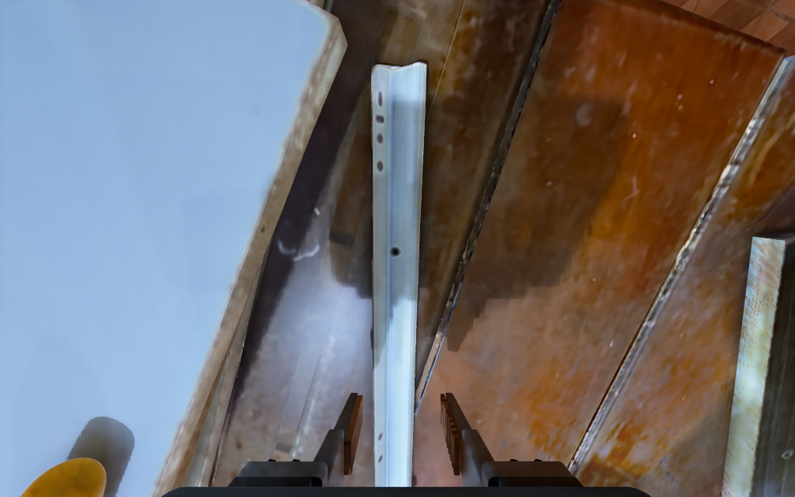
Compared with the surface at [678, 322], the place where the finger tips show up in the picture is lower.
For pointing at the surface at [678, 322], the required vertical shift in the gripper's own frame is up.
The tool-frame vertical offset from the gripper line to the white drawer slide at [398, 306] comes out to 53 millimeters up.
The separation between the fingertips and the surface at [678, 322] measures 193 millimeters.
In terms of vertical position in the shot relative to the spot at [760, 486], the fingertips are further up.
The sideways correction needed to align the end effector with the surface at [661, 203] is 158 millimeters to the right.
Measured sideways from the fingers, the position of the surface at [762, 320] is 228 millimeters to the right.
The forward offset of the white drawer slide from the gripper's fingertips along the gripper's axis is 19 millimeters.
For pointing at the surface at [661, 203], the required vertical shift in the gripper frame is up.
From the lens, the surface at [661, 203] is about 163 millimeters away.
